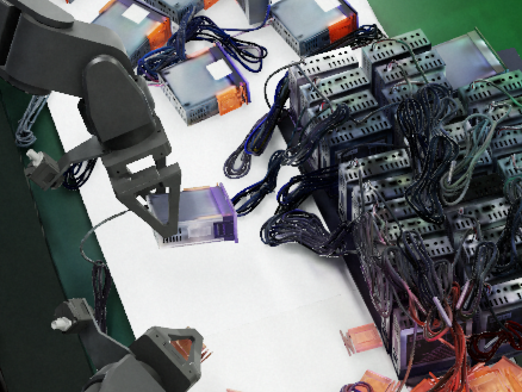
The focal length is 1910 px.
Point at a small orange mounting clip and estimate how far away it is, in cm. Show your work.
Position in the image: (360, 341)
Opposite edges: (344, 343), (377, 333)
Span in the image = √((377 - 344)² + (343 - 333)²) = 34 px
True span ≈ 3.6 cm
Depth = focal length · true span / span in the image = 1910 · 3.6 / 34 = 202.2 cm
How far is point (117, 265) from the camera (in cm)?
202.5
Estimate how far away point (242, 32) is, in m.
2.222
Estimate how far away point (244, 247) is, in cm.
203.1
